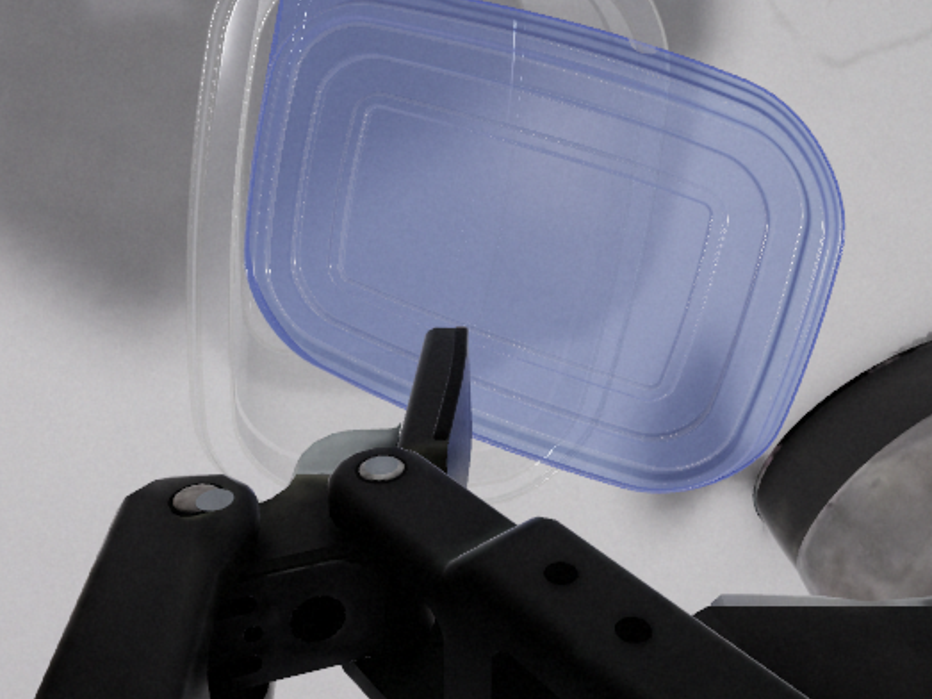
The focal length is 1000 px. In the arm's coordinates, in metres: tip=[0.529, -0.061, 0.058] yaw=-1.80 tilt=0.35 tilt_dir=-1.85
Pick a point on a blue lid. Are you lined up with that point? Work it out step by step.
Blue lid: at (674, 236)
Where the gripper would land: (521, 167)
Offset right in the image: about 0.032 m
Offset up in the image: about -0.013 m
Image right, in the arm's axes = (cos(yaw), sin(yaw)) = (cos(-1.80), sin(-1.80)) = (-0.227, -0.974)
Image up, in the arm's axes = (-sin(yaw), cos(yaw)) = (0.974, -0.227)
Move = offset right * image right + offset up * image up = 0.032 * (-0.227, -0.974) + (-0.013) * (0.974, -0.227) = (-0.020, -0.028) m
Goal = tip + move = (0.529, -0.061) + (-0.020, -0.028) = (0.509, -0.089) m
Length of the move = sqrt((-0.020)^2 + (-0.028)^2) = 0.034 m
Lined up (within 0.02 m)? 0.034 >= 0.02, so no
